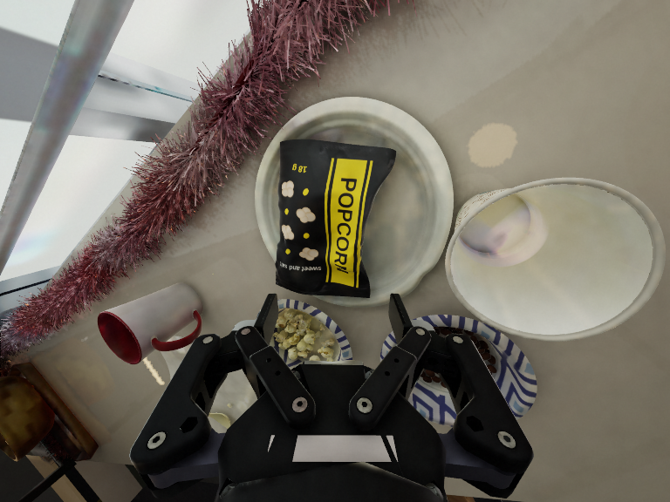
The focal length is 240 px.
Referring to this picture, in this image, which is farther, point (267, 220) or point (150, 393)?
point (150, 393)

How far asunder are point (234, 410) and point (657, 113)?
0.698 m

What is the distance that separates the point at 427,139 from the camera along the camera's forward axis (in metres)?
0.202

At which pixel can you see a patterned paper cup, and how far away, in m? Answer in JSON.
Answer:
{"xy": [514, 237], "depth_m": 0.214}

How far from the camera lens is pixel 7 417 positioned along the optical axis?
80.8 cm

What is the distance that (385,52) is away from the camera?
21.1cm

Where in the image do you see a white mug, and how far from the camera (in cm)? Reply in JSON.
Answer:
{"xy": [126, 338], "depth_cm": 37.1}

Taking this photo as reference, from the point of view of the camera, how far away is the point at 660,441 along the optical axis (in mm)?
231

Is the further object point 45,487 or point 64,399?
point 45,487

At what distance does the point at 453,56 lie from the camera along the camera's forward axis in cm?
19.5

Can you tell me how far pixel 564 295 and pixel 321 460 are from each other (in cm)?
16.9

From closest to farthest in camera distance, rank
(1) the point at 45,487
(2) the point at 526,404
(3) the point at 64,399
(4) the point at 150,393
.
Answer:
(2) the point at 526,404 < (4) the point at 150,393 < (3) the point at 64,399 < (1) the point at 45,487

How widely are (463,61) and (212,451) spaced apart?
296mm

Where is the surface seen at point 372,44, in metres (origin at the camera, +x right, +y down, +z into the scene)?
(0.034, -0.186, 0.212)

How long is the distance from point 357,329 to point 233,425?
239 mm

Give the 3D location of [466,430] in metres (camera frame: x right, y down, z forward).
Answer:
(0.048, 0.066, 0.087)

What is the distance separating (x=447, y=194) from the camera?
8.28 inches

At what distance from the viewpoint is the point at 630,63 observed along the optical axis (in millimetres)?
163

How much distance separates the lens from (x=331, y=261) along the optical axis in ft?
0.798
